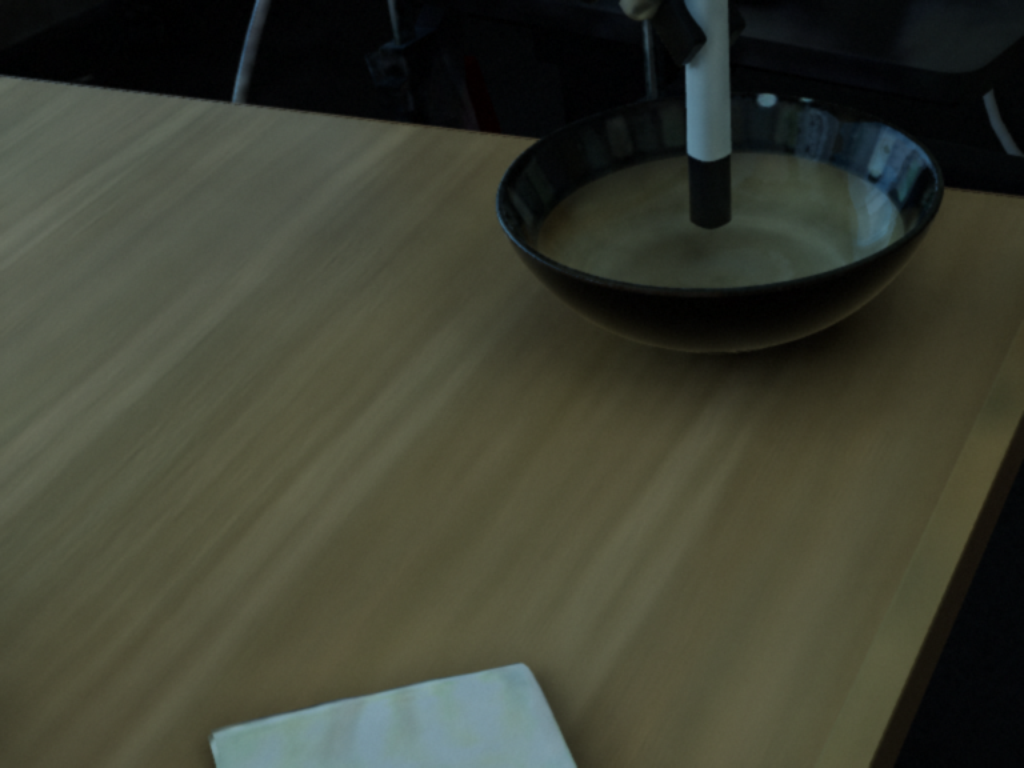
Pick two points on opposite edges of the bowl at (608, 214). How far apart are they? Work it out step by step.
Actual size ≈ 19.2 cm
Edge pixels: (498, 222), (933, 222)
Size in pixels = 933 − 498 = 435 px
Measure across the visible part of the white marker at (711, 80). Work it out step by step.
Actual size ≈ 2.0 cm
Edge pixels: (685, 80), (729, 80)
Size in pixels = 729 − 685 = 44 px
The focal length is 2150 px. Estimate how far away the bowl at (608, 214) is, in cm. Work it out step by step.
Depth = focal length × actual size / size in pixels = 2150 × 19.2 / 435 = 94.9 cm
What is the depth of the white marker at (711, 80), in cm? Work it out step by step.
Depth = focal length × actual size / size in pixels = 2150 × 2.0 / 44 = 97.7 cm
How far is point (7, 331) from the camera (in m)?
1.03
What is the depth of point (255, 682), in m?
0.79
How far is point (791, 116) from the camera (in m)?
1.04
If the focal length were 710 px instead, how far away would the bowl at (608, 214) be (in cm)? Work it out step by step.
Depth = focal length × actual size / size in pixels = 710 × 19.2 / 435 = 31.3 cm
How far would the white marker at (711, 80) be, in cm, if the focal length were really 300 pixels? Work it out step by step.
Depth = focal length × actual size / size in pixels = 300 × 2.0 / 44 = 13.6 cm
